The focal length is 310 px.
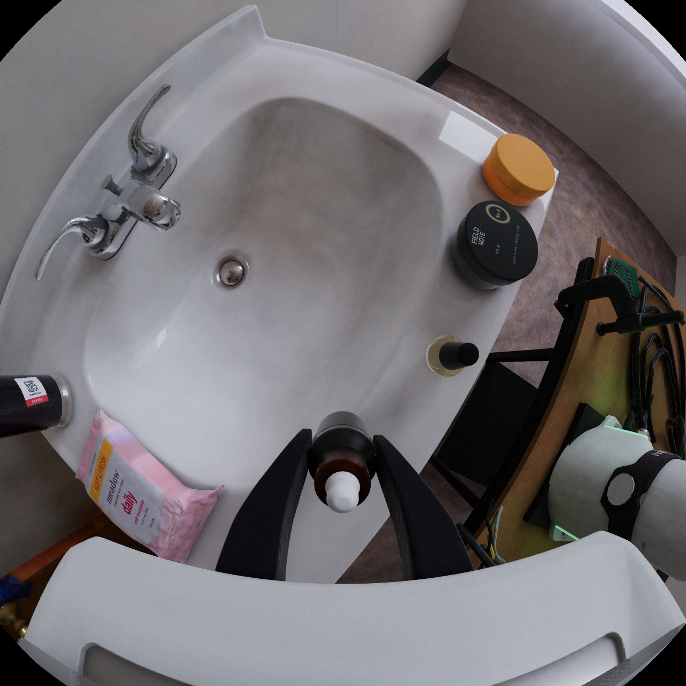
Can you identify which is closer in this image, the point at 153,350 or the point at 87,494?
the point at 153,350

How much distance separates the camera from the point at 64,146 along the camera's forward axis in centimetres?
17.8

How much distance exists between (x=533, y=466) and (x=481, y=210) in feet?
0.998

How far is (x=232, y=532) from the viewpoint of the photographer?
0.087 m

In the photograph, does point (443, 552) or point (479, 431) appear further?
point (479, 431)

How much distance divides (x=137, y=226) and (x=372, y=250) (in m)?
0.274

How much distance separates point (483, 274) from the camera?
0.225 meters

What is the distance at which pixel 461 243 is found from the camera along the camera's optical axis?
228mm

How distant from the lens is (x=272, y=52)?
0.279 m

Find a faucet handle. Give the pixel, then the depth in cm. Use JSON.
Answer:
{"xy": [150, 153], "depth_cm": 22.6}

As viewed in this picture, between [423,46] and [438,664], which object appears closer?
[438,664]

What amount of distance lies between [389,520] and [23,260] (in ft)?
4.189

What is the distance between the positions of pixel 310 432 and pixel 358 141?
31.0cm

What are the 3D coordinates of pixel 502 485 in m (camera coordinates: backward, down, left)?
(-0.319, 0.179, -0.201)

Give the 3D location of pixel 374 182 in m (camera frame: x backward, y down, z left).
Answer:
(-0.322, -0.187, -0.037)

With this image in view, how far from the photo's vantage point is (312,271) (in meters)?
0.383

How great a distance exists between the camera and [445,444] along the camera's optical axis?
932mm

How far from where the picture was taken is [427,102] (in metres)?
0.277

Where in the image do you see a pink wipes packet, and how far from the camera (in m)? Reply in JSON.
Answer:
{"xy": [125, 481], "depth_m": 0.207}
